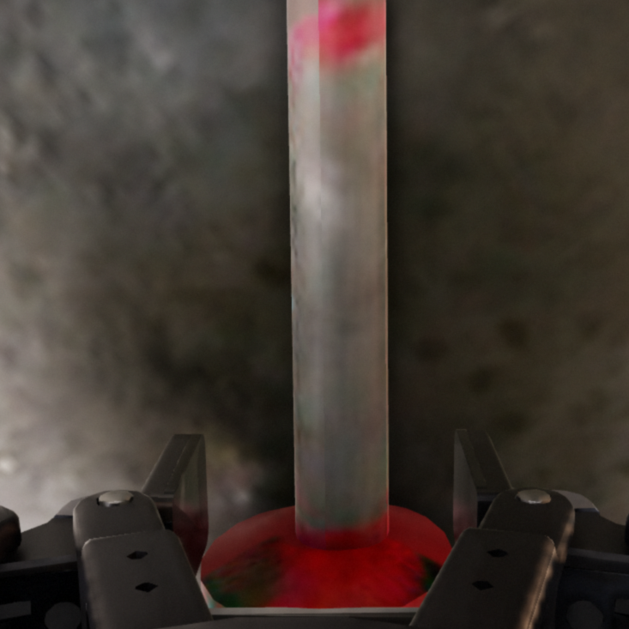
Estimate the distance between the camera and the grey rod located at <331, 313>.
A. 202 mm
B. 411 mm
A
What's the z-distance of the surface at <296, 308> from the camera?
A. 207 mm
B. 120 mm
A
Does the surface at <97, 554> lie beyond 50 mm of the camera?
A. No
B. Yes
B
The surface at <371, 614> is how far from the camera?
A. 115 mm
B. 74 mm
A
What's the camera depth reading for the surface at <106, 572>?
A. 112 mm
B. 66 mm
A
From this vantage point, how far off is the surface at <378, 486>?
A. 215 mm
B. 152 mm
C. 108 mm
A
